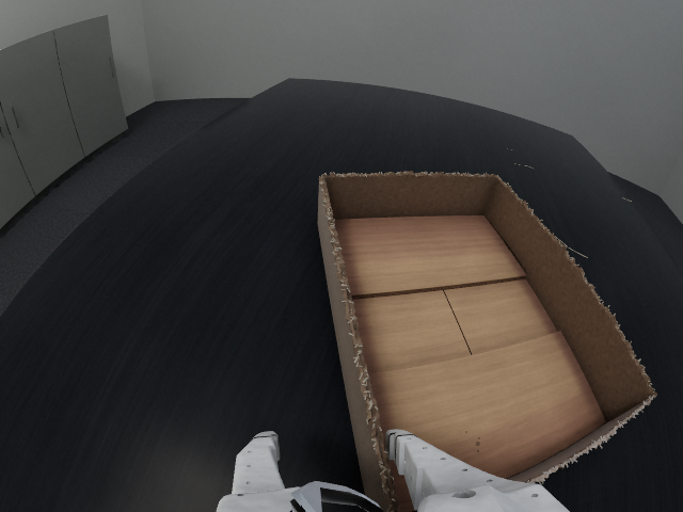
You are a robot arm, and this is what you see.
> Say the depth of the spot at pixel (540, 442). I need it in inches. Just the number.
5.0
> Work out how far the spot at pixel (223, 494) is from the spot at pixel (416, 400). I need it in inches. Just the number.
4.5
> distance from camera to the spot at pixel (416, 400) (inches)? Just the number.
5.9
> Could you estimate how far the spot at pixel (49, 192) is from the camera (inches)? Just the number.
44.4
> Tell me how far into the scene the spot at pixel (541, 412) sits, measured from the camera. I need it in inches. Just the number.
5.5
> distance from the spot at pixel (49, 192) to the spot at pixel (540, 442) (inches)? Just the number.
80.1
> Which is more close to camera, the spot at pixel (61, 392) or the spot at pixel (446, 165)?
spot at pixel (61, 392)
